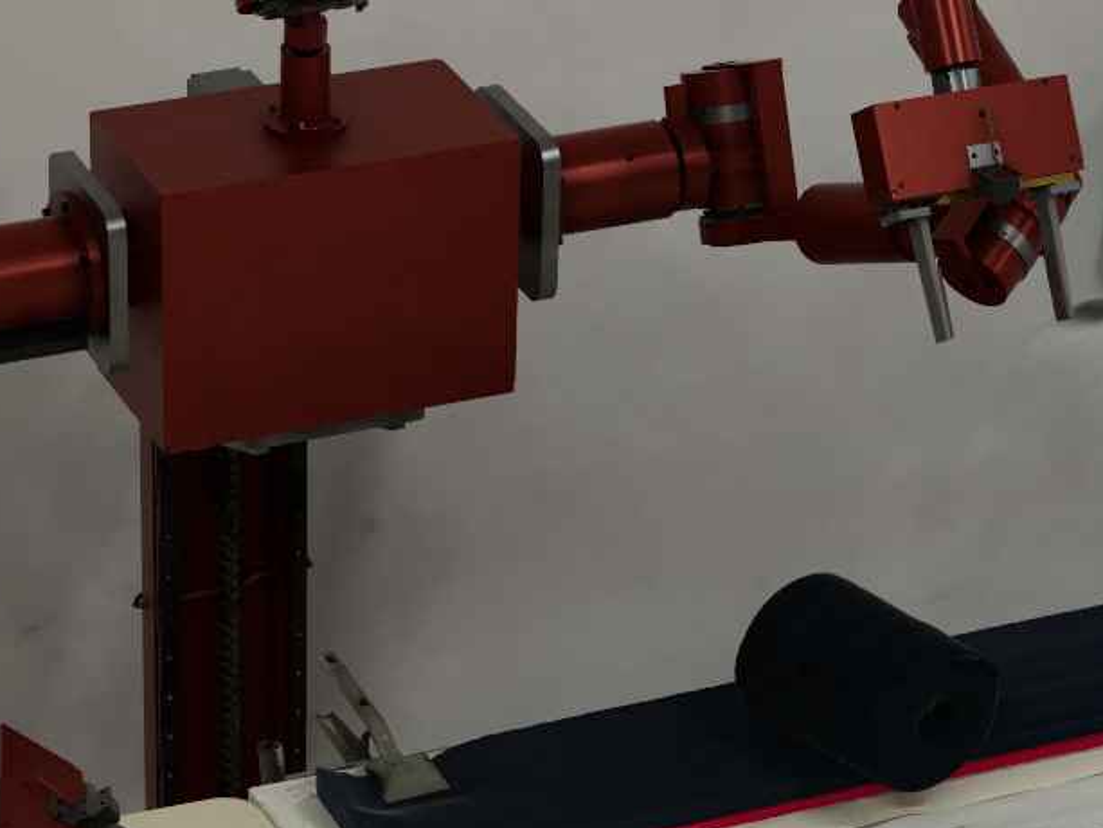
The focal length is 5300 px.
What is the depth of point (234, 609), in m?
4.610
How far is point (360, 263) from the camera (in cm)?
418.9
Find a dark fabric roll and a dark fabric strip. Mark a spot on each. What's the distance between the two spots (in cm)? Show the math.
Dark fabric roll: pixel (817, 692), depth ≈ 413.2 cm
Dark fabric strip: pixel (670, 764), depth ≈ 419.8 cm
Gap in the image plane ≈ 12.6 cm
Depth gap = 419.8 - 413.2 = 6.6 cm
Distance = √(gap in the image plane² + depth gap²) = √(12.6² + 6.6²) = 14.2 cm
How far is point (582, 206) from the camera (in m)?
4.296
